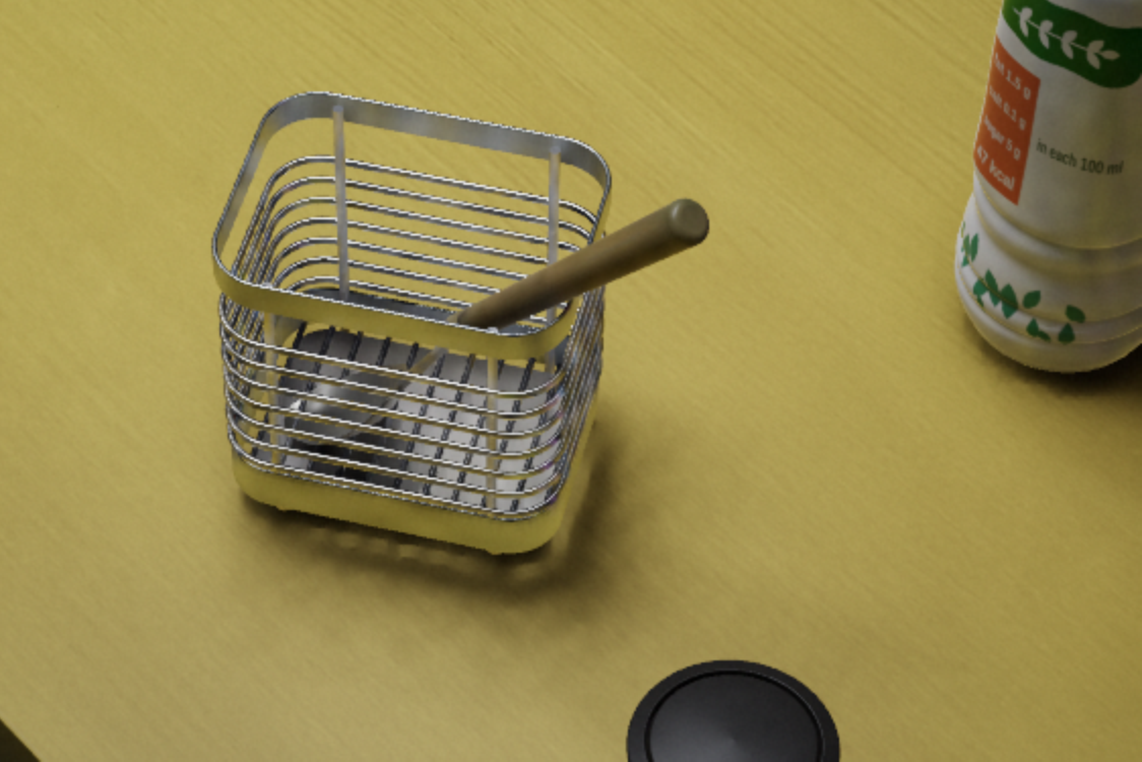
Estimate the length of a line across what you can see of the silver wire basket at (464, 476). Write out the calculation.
Real span ≈ 11.8 cm
Edge pixels: (366, 524), (444, 113)
Apparent span = √((444 - 366)² + (524 - 113)²) = 418 px
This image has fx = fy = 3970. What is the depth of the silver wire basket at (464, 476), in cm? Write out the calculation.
Distance from the camera = focal length × real span / apparent span = 3970 × 11.8 / 418 = 112.1 cm
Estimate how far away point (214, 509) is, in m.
1.143
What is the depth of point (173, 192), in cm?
122.6
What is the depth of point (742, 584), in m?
1.125
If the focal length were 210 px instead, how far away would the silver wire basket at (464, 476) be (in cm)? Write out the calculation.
Distance from the camera = focal length × real span / apparent span = 210 × 11.8 / 418 = 5.9 cm
